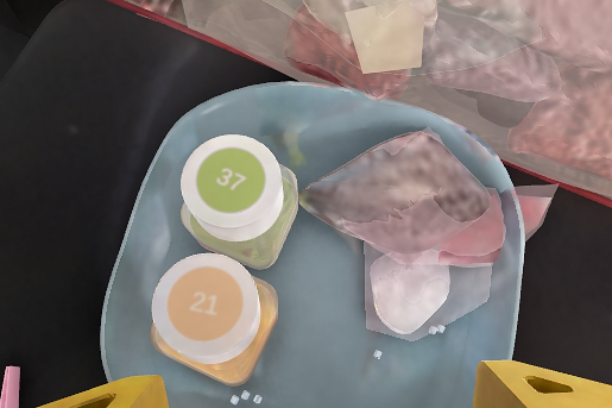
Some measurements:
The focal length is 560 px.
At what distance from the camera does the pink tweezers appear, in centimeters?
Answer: 19.0 centimetres.
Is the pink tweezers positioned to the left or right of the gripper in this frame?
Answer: The answer is left.
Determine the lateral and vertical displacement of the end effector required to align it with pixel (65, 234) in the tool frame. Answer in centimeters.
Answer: It's 9.6 centimetres to the left and 3.7 centimetres down.
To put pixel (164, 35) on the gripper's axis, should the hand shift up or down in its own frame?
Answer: In the end effector's frame, pointing straight at pixel (164, 35) requires the gripper to move up.
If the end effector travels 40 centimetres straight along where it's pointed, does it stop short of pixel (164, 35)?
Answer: No
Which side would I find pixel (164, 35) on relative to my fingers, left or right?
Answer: Should be left.
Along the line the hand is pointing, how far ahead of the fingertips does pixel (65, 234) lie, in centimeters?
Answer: Close to 12.2 centimetres.
